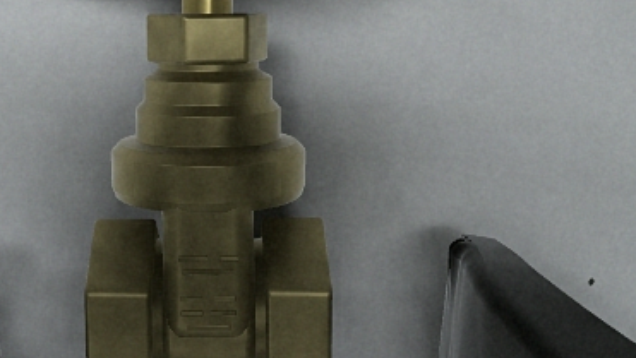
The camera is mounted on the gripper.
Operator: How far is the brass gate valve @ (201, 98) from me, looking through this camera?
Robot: 0.115 meters
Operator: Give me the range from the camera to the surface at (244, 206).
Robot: 0.115 meters
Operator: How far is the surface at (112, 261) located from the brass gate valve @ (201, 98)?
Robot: 0.024 meters
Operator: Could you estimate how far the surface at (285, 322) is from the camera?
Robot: 0.118 meters
